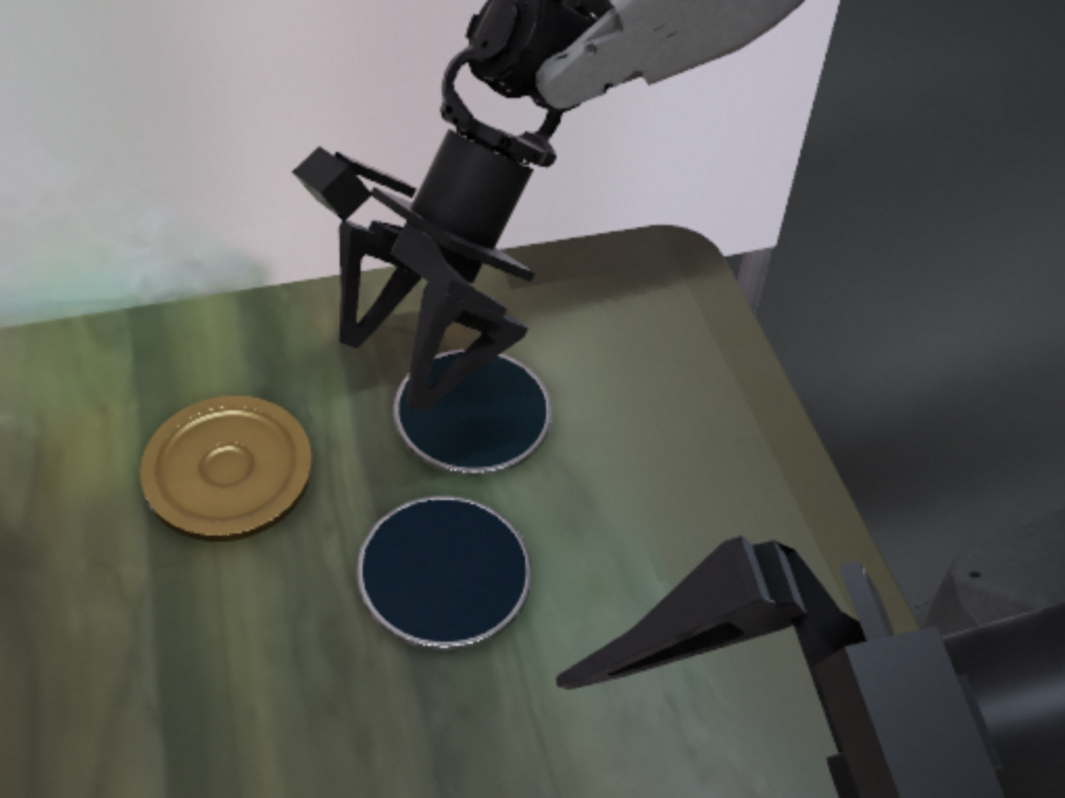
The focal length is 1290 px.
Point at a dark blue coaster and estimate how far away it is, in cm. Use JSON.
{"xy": [472, 563], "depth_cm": 78.3}
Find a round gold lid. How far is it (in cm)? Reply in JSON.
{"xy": [226, 482], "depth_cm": 83.1}
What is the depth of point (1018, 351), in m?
1.859
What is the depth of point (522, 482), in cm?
82.9
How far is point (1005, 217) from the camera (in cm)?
204.9
